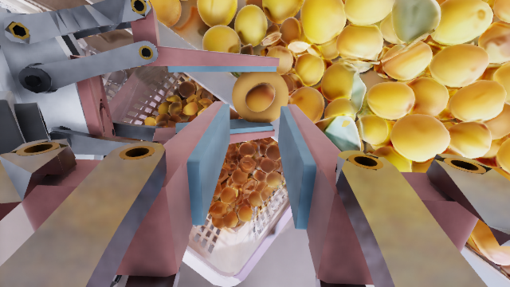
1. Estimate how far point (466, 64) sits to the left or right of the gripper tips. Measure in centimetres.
right 15.4cm
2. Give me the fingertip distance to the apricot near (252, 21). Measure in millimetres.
146mm
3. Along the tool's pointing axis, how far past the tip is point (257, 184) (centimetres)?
31.9cm
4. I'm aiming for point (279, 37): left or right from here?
right
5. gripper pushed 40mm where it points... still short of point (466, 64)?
yes
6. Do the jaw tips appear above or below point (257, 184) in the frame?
above
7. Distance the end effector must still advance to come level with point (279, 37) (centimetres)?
13.3cm
